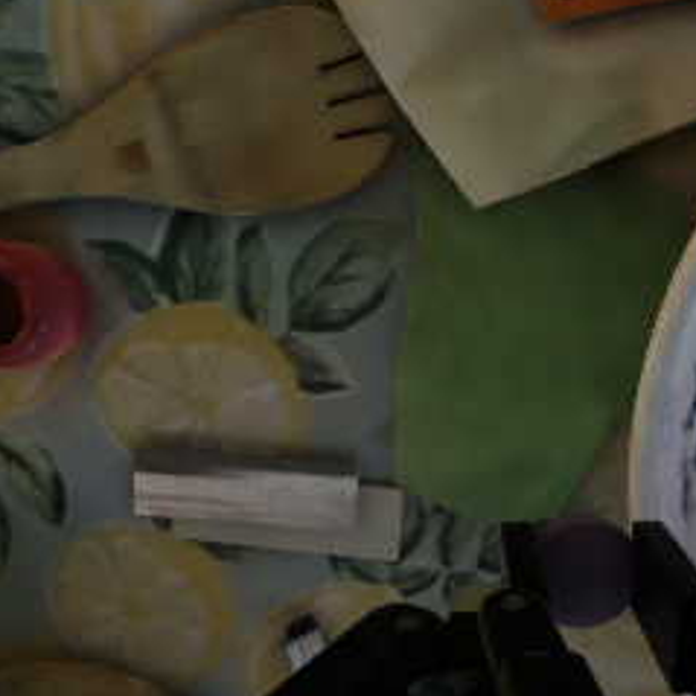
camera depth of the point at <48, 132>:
28.3 cm.
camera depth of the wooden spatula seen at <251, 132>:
26.8 cm.
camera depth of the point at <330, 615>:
29.6 cm.
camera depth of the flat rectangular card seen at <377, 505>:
28.4 cm.
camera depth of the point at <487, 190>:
24.2 cm.
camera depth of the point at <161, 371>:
29.2 cm.
